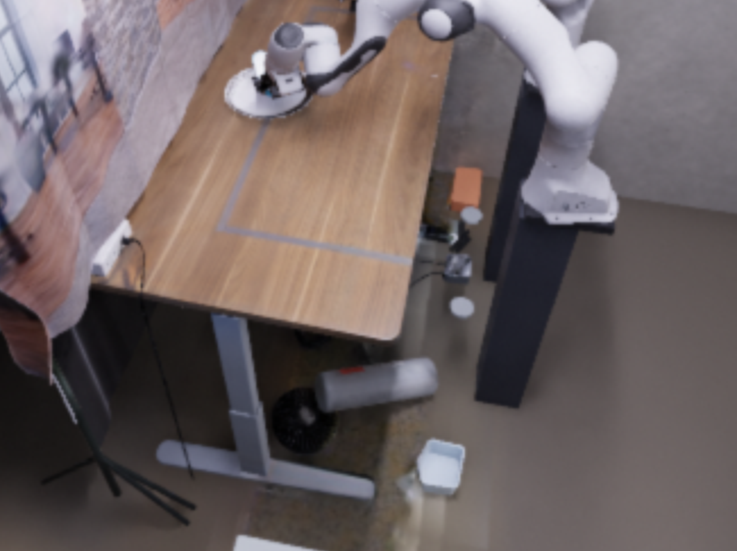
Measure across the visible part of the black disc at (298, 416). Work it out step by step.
Physical size: about 21.2 cm
Edge pixels: (279, 397), (328, 446)
Apparent size = sqrt((328 - 279)^2 + (446 - 397)^2) = 69 px
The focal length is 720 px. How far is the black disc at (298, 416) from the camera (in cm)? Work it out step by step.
Distance = focal length * physical size / apparent size = 720 * 21.2 / 69 = 221.2 cm
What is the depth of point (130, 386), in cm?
238.3
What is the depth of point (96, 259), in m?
1.59
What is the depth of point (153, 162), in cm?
178.3
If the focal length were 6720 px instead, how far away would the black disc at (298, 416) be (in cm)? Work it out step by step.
Distance = focal length * physical size / apparent size = 6720 * 21.2 / 69 = 2064.7 cm
